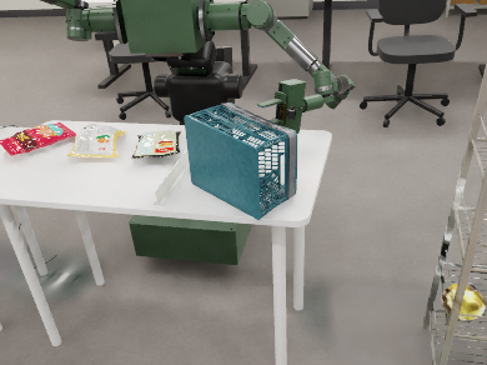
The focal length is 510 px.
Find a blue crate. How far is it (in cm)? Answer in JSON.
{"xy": [221, 158], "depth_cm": 138.8}
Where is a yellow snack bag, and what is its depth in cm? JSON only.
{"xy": [96, 135], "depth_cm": 177.9}
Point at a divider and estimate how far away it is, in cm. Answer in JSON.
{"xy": [160, 194], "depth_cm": 148.4}
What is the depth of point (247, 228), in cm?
250.7
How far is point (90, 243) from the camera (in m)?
2.276
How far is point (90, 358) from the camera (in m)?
2.052
